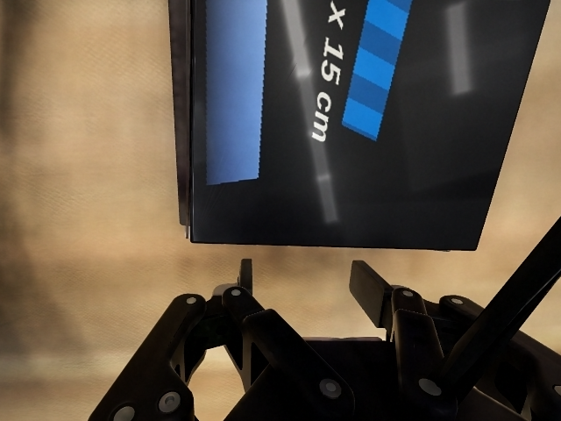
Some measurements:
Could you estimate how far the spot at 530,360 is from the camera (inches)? From where the picture was taken, the spot at 530,360 is about 3.5 in away.
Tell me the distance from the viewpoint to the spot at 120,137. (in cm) Seen from the camera, the spot at 120,137 lies at a depth of 14.1 cm.
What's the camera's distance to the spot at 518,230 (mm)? Seen from the camera, the spot at 518,230 lies at a depth of 192 mm.
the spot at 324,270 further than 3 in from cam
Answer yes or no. yes
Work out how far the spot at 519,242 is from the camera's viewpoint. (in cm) The spot at 519,242 appears at a camera distance of 19.6 cm.
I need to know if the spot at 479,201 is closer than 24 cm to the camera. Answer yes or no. yes
